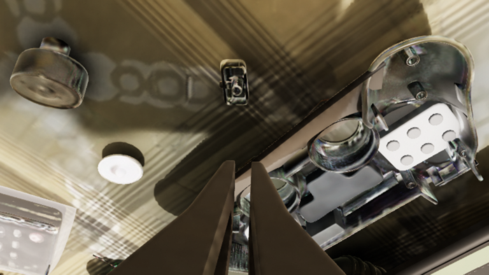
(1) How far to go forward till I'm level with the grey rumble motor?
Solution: Moving straight along its axis, the tool tip reaches the level of the grey rumble motor after 1.5 inches.
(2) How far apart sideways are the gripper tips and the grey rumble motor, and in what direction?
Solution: The left-right offset of the grey rumble motor with respect to the end effector is 3.0 inches to the left.
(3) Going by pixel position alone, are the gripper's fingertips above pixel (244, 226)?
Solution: Yes.
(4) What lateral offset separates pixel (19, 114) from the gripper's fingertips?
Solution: To be in line with pixel (19, 114), the fingertips should slide 4.3 inches to the left.
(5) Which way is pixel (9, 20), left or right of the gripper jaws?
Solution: Pixel (9, 20) lies to the gripper's left.
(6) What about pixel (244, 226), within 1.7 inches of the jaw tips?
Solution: no
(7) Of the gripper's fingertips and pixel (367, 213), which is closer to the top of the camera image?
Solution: The gripper's fingertips are nearer the top of the camera image than pixel (367, 213).
